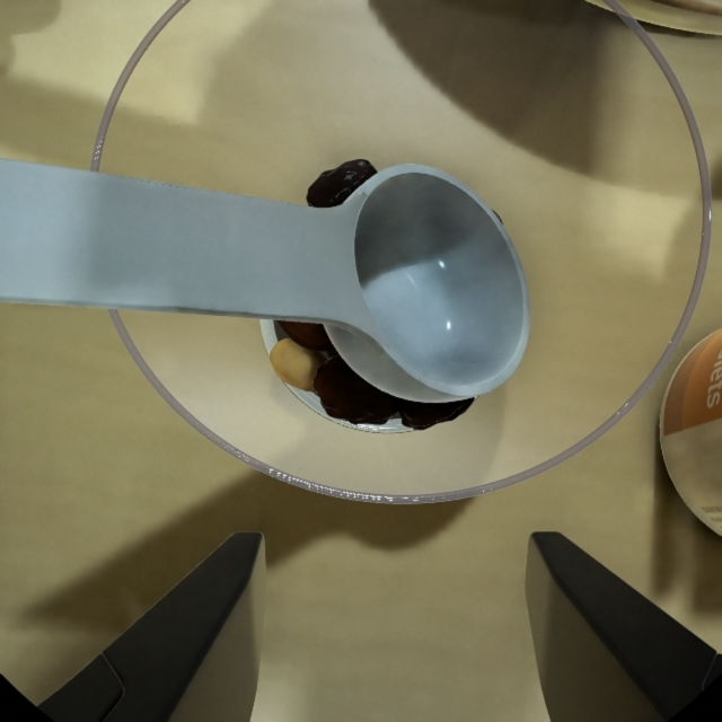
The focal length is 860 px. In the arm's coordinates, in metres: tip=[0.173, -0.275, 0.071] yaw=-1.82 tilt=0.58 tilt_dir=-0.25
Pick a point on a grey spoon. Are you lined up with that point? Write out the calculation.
Grey spoon: pixel (386, 264)
Going straight down, the gripper lands at: (384, 553)
Error right in the picture ≈ 0.001 m
Error up in the picture ≈ 0.058 m
Picture right, in the arm's axes = (cos(yaw), sin(yaw)) = (cos(-1.82), sin(-1.82)) = (-0.247, -0.969)
Picture up, in the arm's axes = (-sin(yaw), cos(yaw)) = (0.969, -0.247)
Move = error right × picture right + error up × picture up = 0.001 × (-0.247, -0.969) + 0.058 × (0.969, -0.247) = (0.056, -0.015) m
New position = tip + move = (0.173, -0.275) + (0.056, -0.015) = (0.229, -0.290) m
Length of the move = √(0.056² + (-0.015)²) = 0.058 m
Lined up (within 0.02 m)? 0.058 ≥ 0.02, so no
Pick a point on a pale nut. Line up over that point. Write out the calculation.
Pale nut: pixel (304, 367)
Going straight down, the gripper lands at: (384, 553)
Error right in the picture ≈ -0.017 m
Error up in the picture ≈ 0.038 m
Picture right, in the arm's axes = (cos(yaw), sin(yaw)) = (cos(-1.82), sin(-1.82)) = (-0.247, -0.969)
Picture up, in the arm's axes = (-sin(yaw), cos(yaw)) = (0.969, -0.247)
Move = error right × picture right + error up × picture up = -0.017 × (-0.247, -0.969) + 0.038 × (0.969, -0.247) = (0.041, 0.007) m
New position = tip + move = (0.173, -0.275) + (0.041, 0.007) = (0.214, -0.268) m
Length of the move = √(0.041² + 0.007²) = 0.042 m
Already lined up (within 0.02 m)? 0.042 ≥ 0.02, so no
